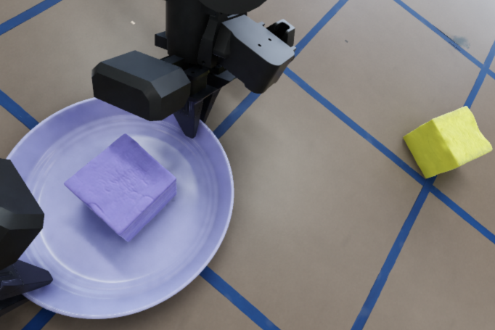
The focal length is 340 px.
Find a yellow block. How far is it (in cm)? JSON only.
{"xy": [438, 143], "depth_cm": 39.2}
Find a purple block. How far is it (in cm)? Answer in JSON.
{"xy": [124, 178], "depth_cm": 27.5}
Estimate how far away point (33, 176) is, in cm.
30.9
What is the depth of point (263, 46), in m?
0.27
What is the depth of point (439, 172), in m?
0.40
